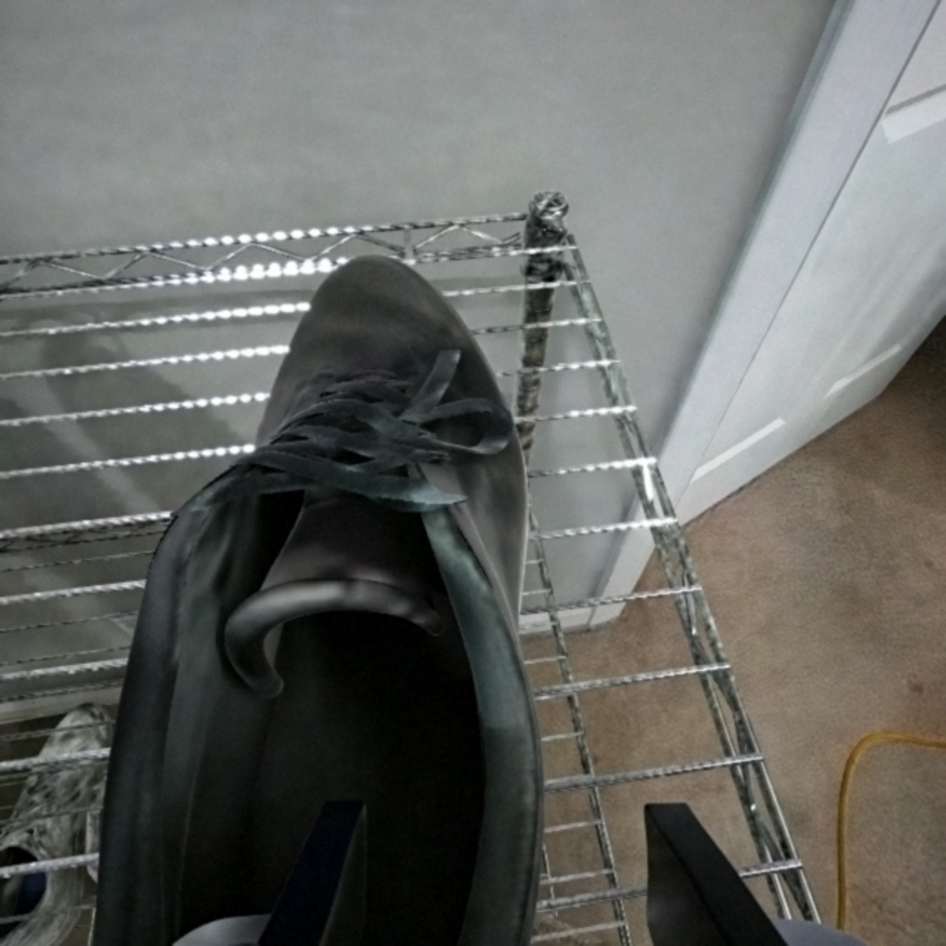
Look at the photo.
Can you tell me how I should move the hand, sideways, vertically and forward or back, to get to the metal wire shoe rack seen at <543, 259>? Reply in plain English.
=> 3.6cm to the right, 21.0cm up and 24.5cm forward in the gripper frame.
If the end effector travels 34cm straight along where it's pointed, does it stop short of pixel <56, 24>? (Y/N)
=> N.
In the gripper's own frame, what is the left/right and up/down move toward pixel <185, 61>? Tell me briefly.
=> That's 16.0cm to the left and 29.9cm up.
Pixel <56, 24> is to the right of the end effector, true? (Y/N)
=> N.
I need to line up with pixel <368, 812>. How far sideways? Tell me briefly.
=> It's 3.7cm to the left.
If the end effector travels 5cm straight along where it's pointed, does it stop short of pixel <368, 812>? (Y/N)
=> Y.
For this image, determine the depth of pixel <185, 61>. Tell me briefly.
=> Roughly 32.2cm from the viewpoint.
In its own camera frame, must the tool tip rise or drop to point straight at pixel <56, 24>? Tell me briefly.
=> Up, as the camera sees it.
